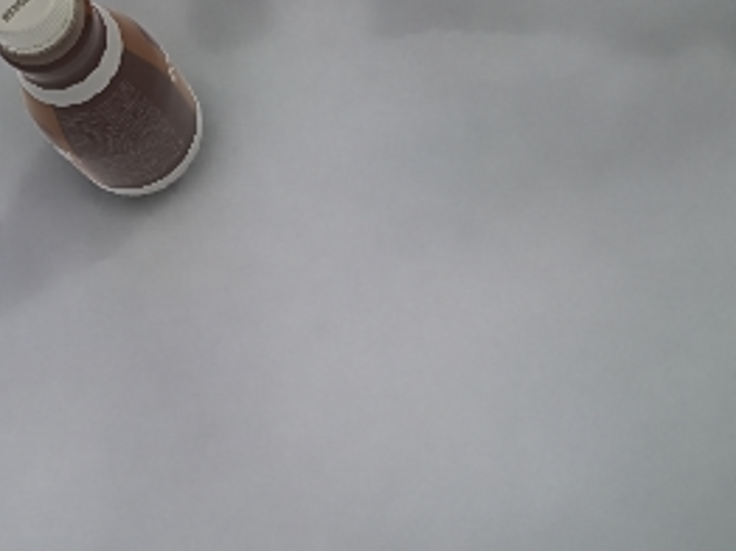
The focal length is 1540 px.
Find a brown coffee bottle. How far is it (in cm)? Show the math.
Position in the image: (82, 91)
Edge pixels: (50, 142), (154, 39)
Span in pixels = √((154 − 50)² + (142 − 39)²) = 146 px
True span ≈ 5.7 cm
Distance from the camera = focal length × true span ÷ span in pixels = 1540 × 5.7 ÷ 146 = 60.1 cm
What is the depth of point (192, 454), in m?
0.64
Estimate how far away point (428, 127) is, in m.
0.65
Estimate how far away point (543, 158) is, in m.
0.63
